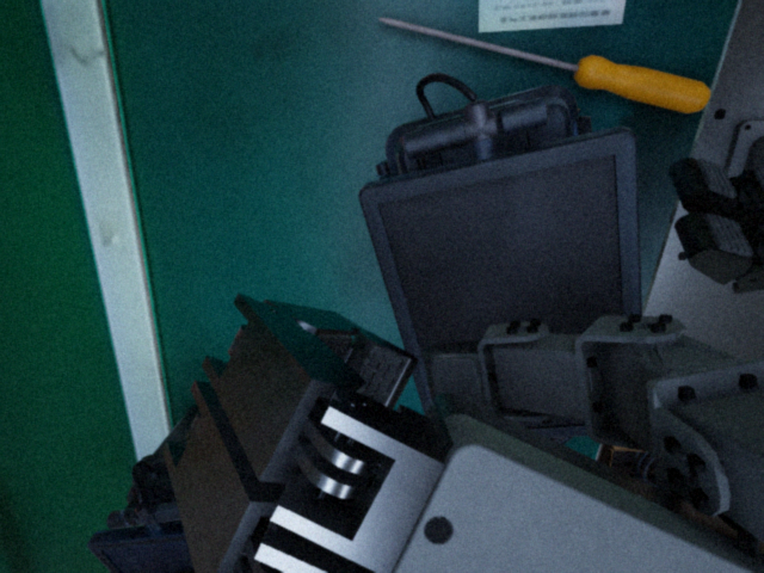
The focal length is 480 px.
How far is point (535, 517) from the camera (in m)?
0.088
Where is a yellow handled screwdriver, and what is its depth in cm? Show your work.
Position in the image: (633, 79)
Edge pixels: (378, 18), (707, 101)
Span in the image = √((707 - 378)² + (101 - 18)²) = 339 px
Actual span ≈ 20.6 cm
Distance = focal length · actual span / span in the image = 480 · 20.6 / 339 = 29.2 cm
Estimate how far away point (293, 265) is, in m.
0.380
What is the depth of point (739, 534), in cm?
10.5
